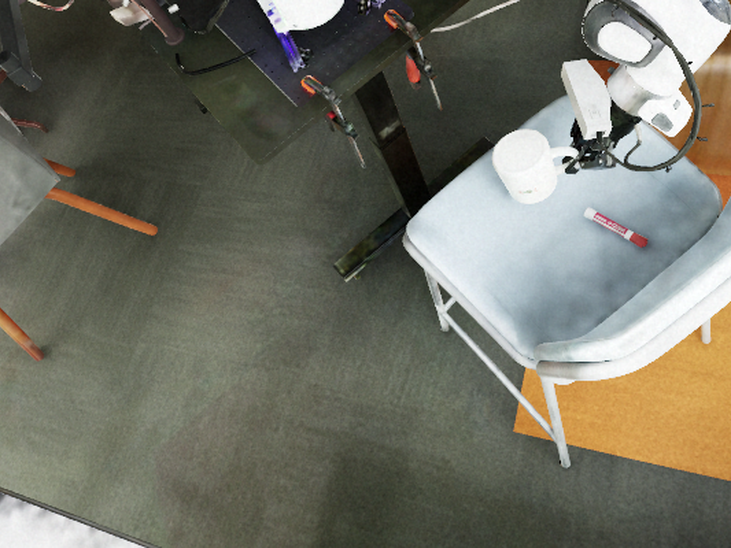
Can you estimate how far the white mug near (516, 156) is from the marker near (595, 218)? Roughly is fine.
0.2 meters
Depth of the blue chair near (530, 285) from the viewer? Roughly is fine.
1.1 meters
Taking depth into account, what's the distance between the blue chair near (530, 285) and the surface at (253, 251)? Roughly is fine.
1.2 meters
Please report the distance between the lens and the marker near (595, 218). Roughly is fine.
1.1 meters
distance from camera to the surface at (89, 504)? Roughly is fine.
1.8 meters
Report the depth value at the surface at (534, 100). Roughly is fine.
2.0 meters
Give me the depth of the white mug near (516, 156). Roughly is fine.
1.0 meters
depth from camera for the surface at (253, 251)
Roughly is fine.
2.1 meters
